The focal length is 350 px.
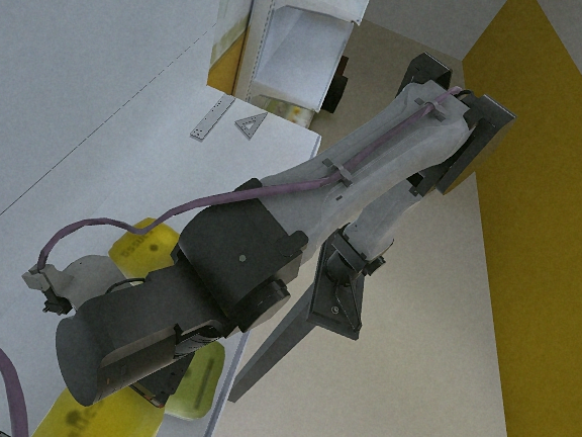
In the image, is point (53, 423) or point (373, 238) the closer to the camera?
point (53, 423)

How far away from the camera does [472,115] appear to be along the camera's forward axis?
0.286 meters

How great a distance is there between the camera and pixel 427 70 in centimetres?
30.4

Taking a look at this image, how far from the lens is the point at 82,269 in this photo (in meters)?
0.318

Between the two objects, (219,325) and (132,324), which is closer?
(132,324)

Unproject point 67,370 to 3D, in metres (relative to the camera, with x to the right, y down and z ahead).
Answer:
(-0.148, 0.101, 0.219)

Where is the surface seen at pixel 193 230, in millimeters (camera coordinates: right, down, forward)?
(-68, 8, 239)

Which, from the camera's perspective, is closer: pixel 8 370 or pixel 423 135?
pixel 8 370

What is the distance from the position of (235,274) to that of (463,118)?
0.211 meters

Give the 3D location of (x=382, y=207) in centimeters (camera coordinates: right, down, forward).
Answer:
(11.5, -1.3, 46.3)

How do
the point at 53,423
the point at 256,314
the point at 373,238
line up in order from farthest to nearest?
the point at 373,238 > the point at 53,423 > the point at 256,314

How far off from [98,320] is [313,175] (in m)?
0.169

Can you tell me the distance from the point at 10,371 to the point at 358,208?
0.245m

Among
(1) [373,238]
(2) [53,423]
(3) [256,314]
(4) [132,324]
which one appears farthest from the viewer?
(1) [373,238]

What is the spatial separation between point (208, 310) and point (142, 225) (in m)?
0.380

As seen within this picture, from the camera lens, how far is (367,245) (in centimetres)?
53.9

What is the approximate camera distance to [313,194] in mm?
252

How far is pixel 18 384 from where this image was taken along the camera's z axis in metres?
0.158

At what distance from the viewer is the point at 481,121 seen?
291 mm

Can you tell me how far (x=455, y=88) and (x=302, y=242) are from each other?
0.192 metres

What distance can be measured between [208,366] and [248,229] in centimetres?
32.2

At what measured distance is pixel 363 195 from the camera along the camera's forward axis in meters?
0.268

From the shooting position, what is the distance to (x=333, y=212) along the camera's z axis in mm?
251
